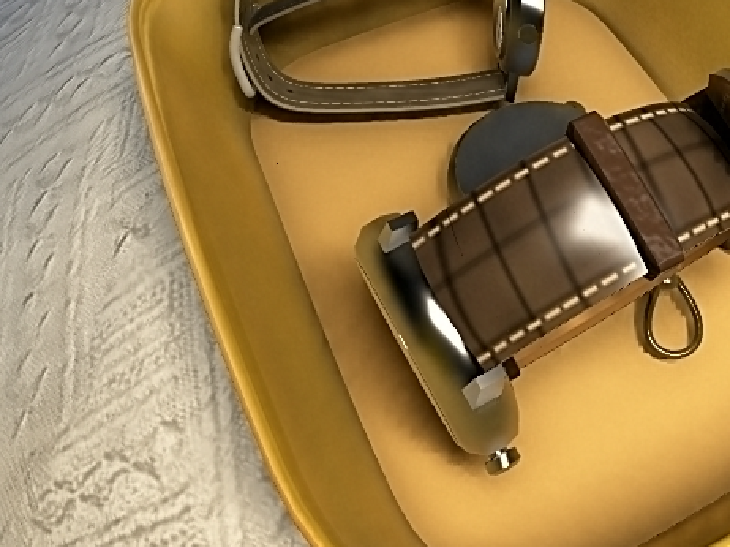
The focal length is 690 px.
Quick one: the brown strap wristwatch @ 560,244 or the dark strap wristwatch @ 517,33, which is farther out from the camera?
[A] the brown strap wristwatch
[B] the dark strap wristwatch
B
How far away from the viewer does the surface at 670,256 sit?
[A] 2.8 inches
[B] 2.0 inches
A
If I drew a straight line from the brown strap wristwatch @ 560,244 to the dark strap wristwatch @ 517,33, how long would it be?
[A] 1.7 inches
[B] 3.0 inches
B
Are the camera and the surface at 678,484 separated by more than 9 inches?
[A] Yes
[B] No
B
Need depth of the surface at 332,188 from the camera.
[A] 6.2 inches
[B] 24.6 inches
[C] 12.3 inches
A
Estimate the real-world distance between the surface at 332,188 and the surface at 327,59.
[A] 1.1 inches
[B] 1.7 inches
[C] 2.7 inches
B
